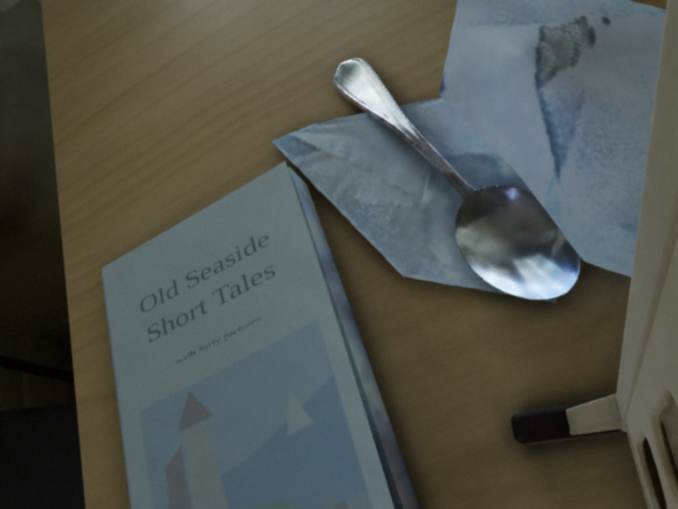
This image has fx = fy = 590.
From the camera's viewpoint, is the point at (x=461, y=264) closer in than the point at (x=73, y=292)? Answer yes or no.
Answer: Yes
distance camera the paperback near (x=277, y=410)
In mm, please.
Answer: 263
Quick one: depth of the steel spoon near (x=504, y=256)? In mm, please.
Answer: 272
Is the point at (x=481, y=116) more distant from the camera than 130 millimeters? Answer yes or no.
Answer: Yes
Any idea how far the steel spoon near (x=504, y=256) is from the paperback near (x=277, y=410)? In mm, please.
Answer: 124
